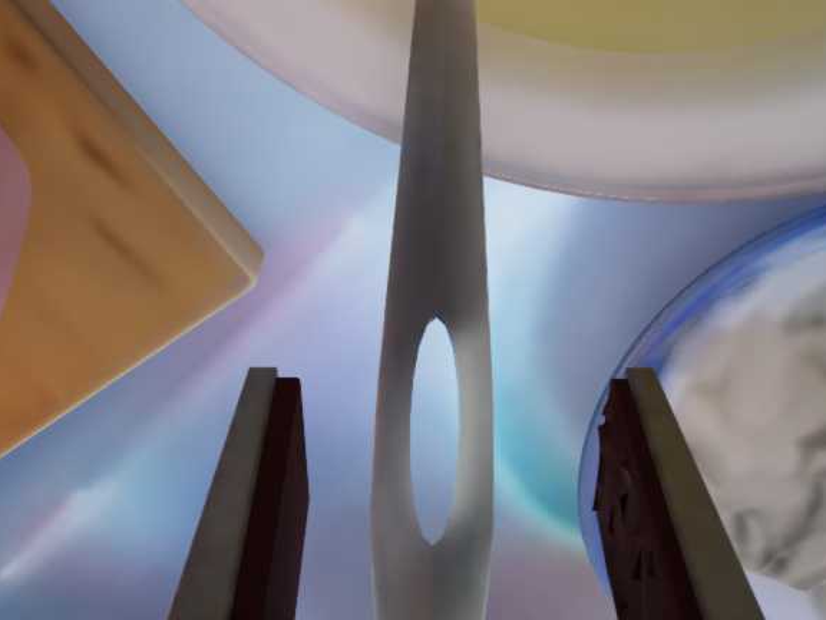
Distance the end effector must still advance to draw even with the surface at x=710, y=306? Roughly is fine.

14 centimetres

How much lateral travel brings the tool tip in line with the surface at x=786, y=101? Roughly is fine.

6 centimetres right

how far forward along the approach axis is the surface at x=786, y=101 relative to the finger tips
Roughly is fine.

6 centimetres

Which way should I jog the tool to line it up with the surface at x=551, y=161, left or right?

Right

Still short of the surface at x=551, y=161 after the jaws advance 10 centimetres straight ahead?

No

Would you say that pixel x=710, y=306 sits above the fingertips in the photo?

Yes

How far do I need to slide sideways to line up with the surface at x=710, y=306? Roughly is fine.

8 centimetres right

